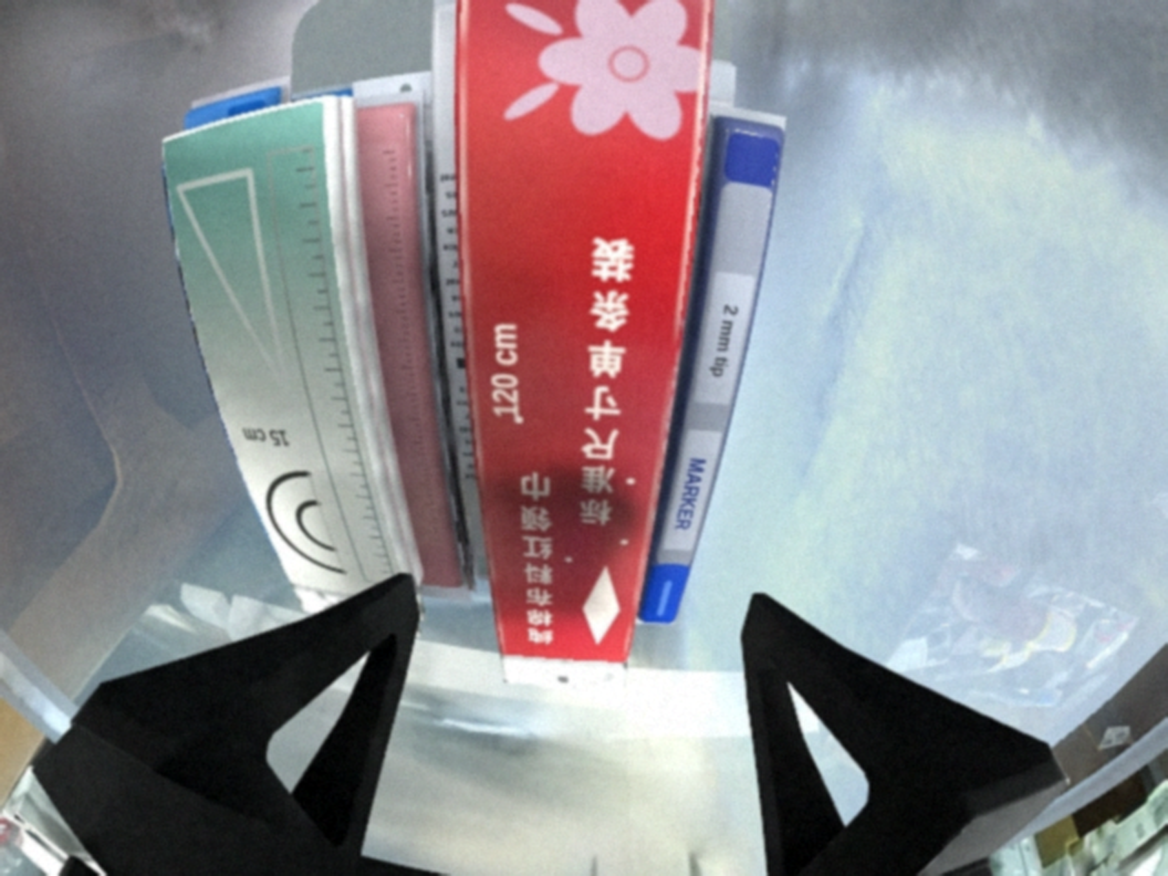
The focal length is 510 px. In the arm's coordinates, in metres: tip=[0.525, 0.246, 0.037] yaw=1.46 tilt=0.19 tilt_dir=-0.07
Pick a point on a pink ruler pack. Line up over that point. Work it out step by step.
Pink ruler pack: pixel (429, 482)
Where the gripper would land: (589, 459)
Error right in the image: about -0.060 m
Error up in the image: about -0.027 m
Image right, in the arm's axes = (cos(yaw), sin(yaw)) = (cos(1.46), sin(1.46)) = (0.111, 0.994)
Image up, in the arm's axes = (-sin(yaw), cos(yaw)) = (-0.994, 0.111)
Move = error right * image right + error up * image up = -0.060 * (0.111, 0.994) + (-0.027) * (-0.994, 0.111) = (0.020, -0.063) m
New position = tip + move = (0.525, 0.246) + (0.020, -0.063) = (0.545, 0.183) m
Distance to move = sqrt(0.020^2 + (-0.063)^2) = 0.066 m
Lined up before the move (within 0.02 m)? 0.066 >= 0.02, so no
